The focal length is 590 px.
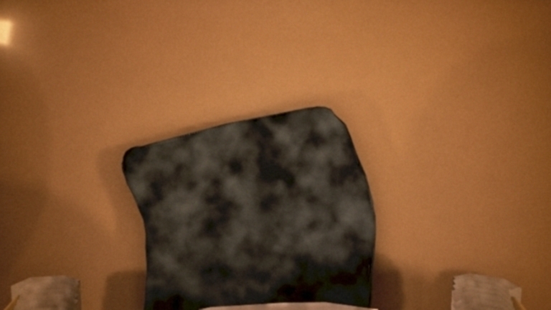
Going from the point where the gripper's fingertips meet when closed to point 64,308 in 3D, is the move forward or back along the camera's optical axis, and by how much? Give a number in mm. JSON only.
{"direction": "back", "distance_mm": 51}

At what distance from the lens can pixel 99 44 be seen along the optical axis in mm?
213

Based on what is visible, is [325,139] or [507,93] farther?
[507,93]

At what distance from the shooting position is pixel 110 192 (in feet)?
0.68

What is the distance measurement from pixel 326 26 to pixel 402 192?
0.208ft

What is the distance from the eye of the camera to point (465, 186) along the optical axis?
0.20m

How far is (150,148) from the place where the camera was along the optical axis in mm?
179

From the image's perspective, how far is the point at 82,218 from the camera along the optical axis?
0.21m

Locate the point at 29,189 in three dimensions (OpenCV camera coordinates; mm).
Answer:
(-87, 12, 209)

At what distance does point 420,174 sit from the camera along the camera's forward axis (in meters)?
0.20

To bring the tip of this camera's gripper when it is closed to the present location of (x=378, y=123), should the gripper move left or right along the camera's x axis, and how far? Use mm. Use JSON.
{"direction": "right", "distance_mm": 37}

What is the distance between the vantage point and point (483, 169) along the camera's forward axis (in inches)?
7.73

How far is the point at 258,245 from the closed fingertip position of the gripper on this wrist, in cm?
1.2

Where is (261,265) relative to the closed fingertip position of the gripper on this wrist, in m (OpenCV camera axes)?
(-0.002, -0.005, 0.002)

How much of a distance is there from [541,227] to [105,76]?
6.21 inches

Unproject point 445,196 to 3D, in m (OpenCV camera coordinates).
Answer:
(0.057, 0.014, 0.196)

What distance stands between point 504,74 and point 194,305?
0.415ft

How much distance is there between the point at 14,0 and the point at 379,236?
0.16 m

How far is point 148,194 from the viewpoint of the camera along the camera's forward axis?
17.7cm

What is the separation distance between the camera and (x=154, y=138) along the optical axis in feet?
0.68

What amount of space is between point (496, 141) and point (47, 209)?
0.16 m

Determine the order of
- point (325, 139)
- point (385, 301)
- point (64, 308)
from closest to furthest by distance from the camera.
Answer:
point (64, 308) → point (325, 139) → point (385, 301)

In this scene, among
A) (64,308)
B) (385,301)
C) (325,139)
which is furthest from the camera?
(385,301)

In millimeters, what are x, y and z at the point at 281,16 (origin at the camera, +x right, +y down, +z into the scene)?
(2, -49, 208)

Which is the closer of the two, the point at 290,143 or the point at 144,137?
the point at 290,143

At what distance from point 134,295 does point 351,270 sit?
0.08 m
